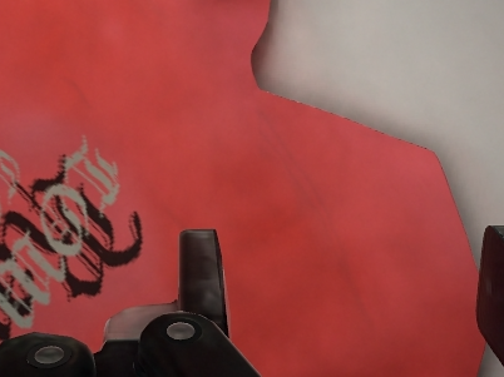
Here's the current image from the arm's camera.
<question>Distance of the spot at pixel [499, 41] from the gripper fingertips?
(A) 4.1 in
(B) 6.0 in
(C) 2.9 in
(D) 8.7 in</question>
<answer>D</answer>
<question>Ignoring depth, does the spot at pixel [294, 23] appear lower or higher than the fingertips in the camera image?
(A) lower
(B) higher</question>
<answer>B</answer>
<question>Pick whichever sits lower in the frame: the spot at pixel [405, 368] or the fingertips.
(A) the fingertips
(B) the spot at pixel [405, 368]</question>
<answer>B</answer>
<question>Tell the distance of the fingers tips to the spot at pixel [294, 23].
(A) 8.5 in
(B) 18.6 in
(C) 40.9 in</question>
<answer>A</answer>
